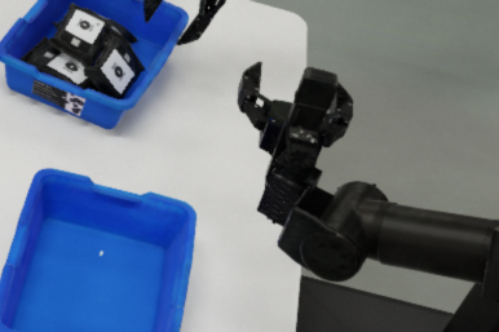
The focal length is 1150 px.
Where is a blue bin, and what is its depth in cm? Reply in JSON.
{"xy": [76, 290], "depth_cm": 159.2}
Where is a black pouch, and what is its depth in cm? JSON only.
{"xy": [115, 70], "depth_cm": 188.3}
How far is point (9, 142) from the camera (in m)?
1.77
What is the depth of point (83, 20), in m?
1.94
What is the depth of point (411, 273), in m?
2.93
